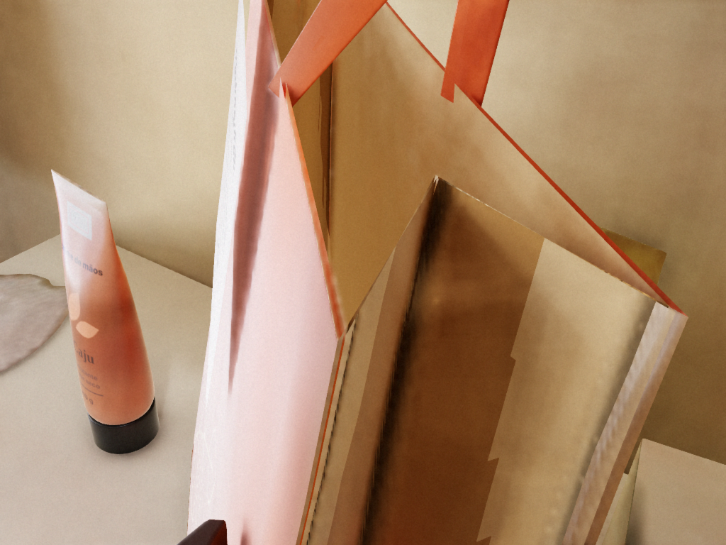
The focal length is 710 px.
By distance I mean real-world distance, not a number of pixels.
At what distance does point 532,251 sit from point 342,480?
3.1 cm

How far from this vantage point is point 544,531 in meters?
0.07

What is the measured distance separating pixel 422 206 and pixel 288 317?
21mm

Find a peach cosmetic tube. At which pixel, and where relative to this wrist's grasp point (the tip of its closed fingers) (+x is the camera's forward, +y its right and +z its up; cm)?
(118, 367), offset (21.5, -11.5, 0.1)

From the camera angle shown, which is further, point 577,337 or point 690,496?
point 690,496

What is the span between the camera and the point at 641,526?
0.706ft

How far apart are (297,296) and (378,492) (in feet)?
0.12

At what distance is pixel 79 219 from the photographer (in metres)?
0.30

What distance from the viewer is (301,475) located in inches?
2.45

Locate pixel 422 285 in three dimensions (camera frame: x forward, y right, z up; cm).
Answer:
(8.0, 0.7, -0.1)

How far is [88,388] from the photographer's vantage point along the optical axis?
0.34 m

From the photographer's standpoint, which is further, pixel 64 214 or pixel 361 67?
pixel 64 214

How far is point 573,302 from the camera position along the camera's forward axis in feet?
0.21

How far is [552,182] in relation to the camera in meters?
0.08

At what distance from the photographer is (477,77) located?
10.5cm

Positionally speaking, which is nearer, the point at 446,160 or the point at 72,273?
the point at 446,160

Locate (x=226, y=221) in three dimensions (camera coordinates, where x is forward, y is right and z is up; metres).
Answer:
(0.146, -0.028, 0.010)
